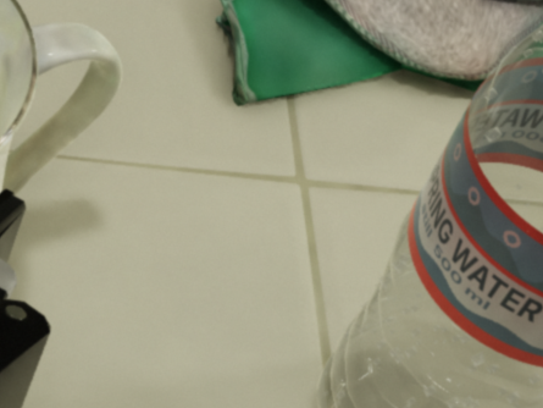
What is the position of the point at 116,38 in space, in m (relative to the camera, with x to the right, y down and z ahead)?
(-0.059, -0.063, 0.436)

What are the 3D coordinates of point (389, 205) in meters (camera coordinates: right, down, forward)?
(0.042, 0.000, 0.422)

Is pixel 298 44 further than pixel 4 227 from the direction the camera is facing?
Yes

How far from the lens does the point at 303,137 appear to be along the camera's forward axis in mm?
431

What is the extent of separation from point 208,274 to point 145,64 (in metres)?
0.093

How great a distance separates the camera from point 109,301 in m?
0.367

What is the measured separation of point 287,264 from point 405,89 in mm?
104

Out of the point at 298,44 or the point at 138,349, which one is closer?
the point at 138,349

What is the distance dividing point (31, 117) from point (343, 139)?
0.116 meters

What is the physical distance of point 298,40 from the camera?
447mm

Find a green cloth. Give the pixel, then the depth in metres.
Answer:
(454,36), 0.454 metres

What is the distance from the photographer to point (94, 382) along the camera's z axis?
349 mm

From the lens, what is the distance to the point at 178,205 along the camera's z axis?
0.396 meters

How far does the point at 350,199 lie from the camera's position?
1.375 ft

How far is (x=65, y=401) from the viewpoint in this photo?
34.3cm

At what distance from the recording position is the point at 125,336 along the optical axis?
361 millimetres

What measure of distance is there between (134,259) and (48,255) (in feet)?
0.093

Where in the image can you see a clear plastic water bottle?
[526, 233]
